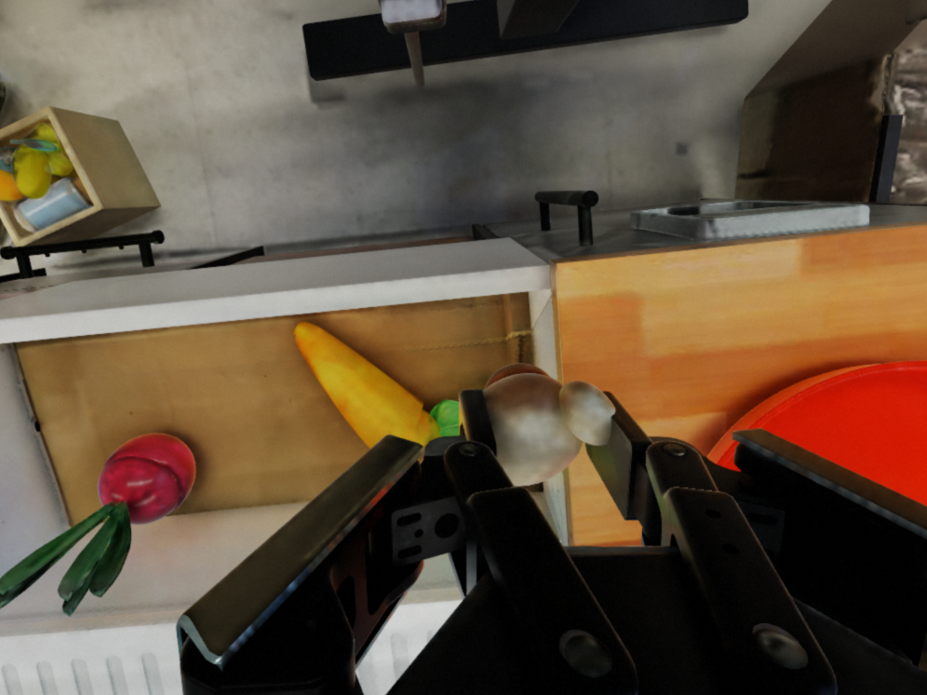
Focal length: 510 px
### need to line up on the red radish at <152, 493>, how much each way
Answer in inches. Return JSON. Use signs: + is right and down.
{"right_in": -7.7, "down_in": 4.0}

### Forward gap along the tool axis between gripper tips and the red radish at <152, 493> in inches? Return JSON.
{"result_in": 4.5}

